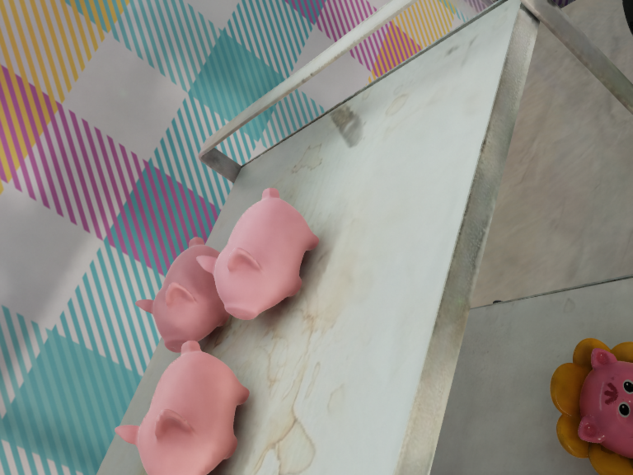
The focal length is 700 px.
What's the spatial distance between the surface at <15, 298> and the pink plastic toy @ <193, 447> in m? Round it. Answer: 0.39m.
Give the 3D distance separating the surface at <94, 430> and the surface at <400, 157>. Report lengths in m. Round it. Answer: 0.42m.
Of the two, the pink plastic toy @ <193, 447> and the surface at <15, 298>, which one is farther back? Answer: The surface at <15, 298>.
Work out which of the surface at <400, 157> and the surface at <568, 253> is closer to the camera. Answer: The surface at <400, 157>.
